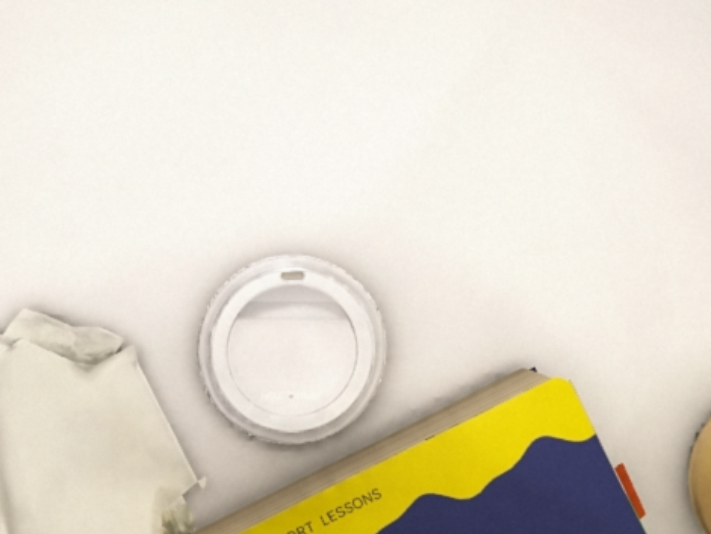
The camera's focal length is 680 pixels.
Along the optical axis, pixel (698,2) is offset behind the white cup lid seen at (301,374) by 0.060 meters.
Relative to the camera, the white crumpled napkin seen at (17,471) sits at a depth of 0.294 meters.
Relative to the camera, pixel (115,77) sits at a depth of 0.326 meters.
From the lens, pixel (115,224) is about 0.320 meters away.
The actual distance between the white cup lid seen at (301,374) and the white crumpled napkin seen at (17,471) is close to 0.139 meters.
